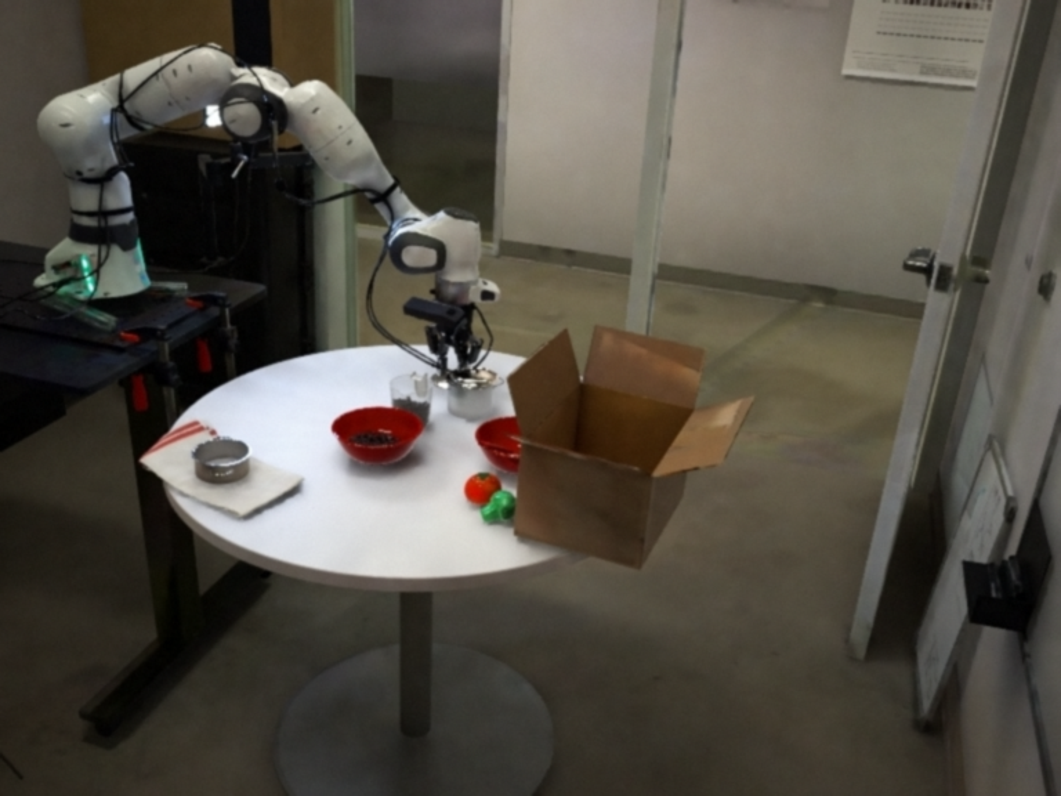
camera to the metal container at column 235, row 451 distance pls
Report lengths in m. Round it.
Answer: 1.8m
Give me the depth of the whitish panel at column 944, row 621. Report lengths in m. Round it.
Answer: 2.4m
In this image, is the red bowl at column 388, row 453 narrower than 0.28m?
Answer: Yes
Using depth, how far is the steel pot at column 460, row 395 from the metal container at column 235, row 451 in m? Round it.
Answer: 0.4m
